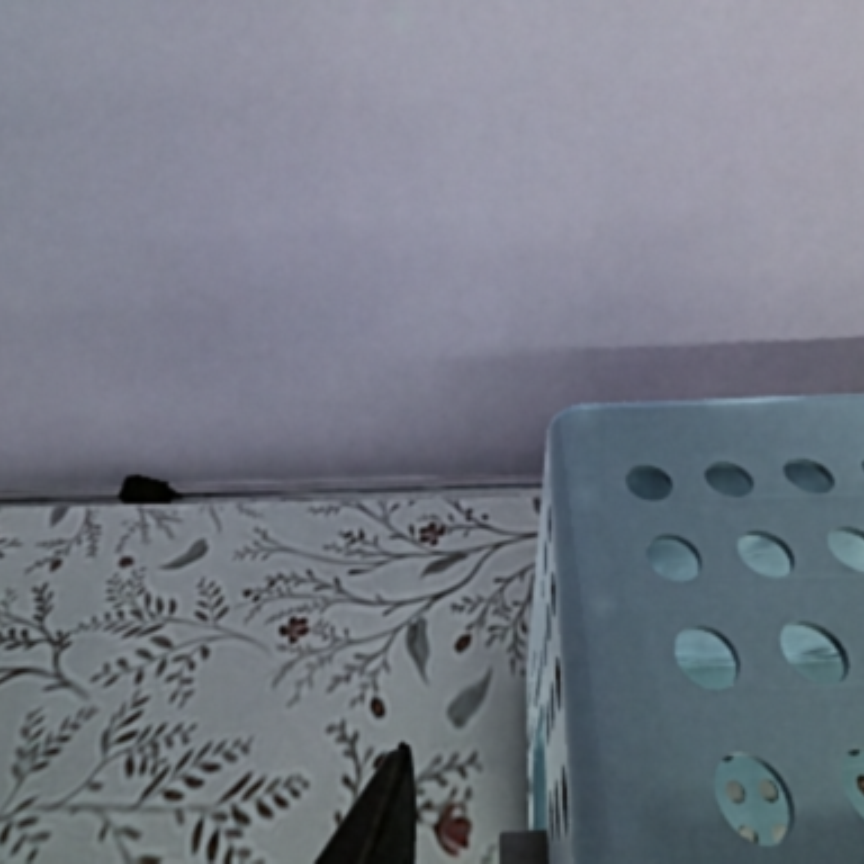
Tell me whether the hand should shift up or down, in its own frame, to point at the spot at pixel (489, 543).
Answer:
Down
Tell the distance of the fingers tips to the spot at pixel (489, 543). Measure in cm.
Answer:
Roughly 22 centimetres
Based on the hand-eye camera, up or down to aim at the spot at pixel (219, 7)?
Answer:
Up
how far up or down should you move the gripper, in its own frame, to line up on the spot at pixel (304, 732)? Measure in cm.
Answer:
Down 13 centimetres
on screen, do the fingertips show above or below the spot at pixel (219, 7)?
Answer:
Below
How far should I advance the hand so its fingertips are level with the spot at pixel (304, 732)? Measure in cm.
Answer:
Roughly 11 centimetres
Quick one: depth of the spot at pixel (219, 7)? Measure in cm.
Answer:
Roughly 15 centimetres
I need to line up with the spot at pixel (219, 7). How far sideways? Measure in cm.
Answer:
Left 10 centimetres
